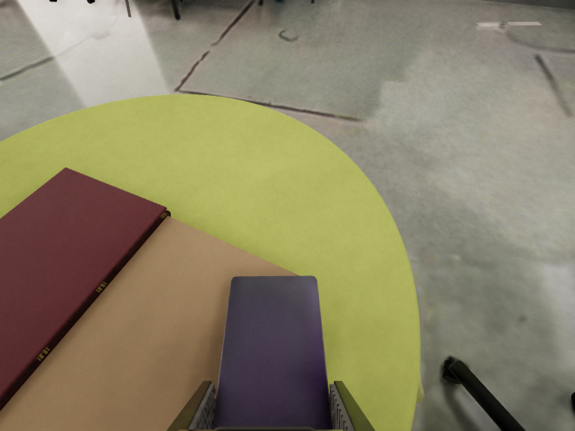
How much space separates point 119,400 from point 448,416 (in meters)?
0.979

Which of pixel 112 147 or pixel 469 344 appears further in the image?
pixel 469 344

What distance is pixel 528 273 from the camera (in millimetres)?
1068

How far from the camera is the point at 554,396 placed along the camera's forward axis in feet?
2.771

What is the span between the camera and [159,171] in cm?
34.8

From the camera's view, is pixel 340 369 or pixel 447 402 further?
pixel 447 402

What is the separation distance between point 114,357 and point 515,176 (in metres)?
1.738

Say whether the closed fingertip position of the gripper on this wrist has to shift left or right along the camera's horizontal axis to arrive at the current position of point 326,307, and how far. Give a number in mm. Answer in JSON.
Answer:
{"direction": "right", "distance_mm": 46}

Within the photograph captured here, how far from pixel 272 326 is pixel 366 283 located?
140 millimetres

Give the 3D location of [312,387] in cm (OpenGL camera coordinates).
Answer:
(1.3, -9.5, -14.7)

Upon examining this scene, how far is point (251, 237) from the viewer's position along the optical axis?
29.8 cm

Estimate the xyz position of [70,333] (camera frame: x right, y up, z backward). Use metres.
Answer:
(-0.171, -0.092, -0.199)

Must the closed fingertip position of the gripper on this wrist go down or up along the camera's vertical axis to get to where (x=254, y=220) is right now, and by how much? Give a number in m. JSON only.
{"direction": "up", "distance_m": 0.099}

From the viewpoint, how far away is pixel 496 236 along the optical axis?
1158 mm

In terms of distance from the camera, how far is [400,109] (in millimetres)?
1635

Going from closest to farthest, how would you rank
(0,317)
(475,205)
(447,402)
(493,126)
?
1. (0,317)
2. (447,402)
3. (475,205)
4. (493,126)

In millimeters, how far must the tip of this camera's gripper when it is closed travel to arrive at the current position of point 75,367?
152

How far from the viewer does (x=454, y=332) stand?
3.064ft

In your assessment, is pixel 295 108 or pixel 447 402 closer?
pixel 447 402

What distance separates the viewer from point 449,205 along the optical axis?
1.240 meters

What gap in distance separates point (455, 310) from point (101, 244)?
1.118 meters

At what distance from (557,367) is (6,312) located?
4.463ft

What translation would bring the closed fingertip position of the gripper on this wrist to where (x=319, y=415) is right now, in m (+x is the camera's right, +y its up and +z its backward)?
(0.025, 0.000, 0.011)

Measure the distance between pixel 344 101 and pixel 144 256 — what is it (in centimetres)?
168.8

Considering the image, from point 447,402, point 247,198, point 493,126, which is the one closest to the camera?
point 247,198

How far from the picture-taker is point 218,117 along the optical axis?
415mm

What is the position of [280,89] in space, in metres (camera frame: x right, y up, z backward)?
(-0.052, 0.827, -1.720)
